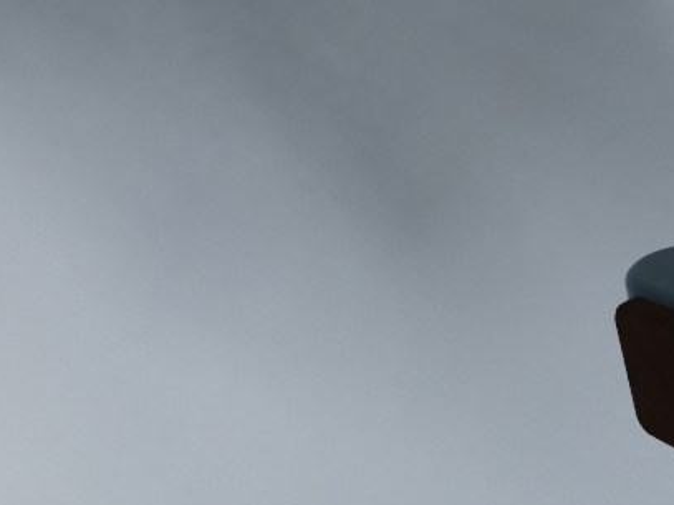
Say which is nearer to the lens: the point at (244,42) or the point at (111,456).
The point at (244,42).

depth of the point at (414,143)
About 342 mm.

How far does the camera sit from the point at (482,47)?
About 329 mm.

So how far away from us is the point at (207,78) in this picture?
About 337 mm.

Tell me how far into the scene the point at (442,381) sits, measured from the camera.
About 373 mm.

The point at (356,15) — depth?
About 327 mm.

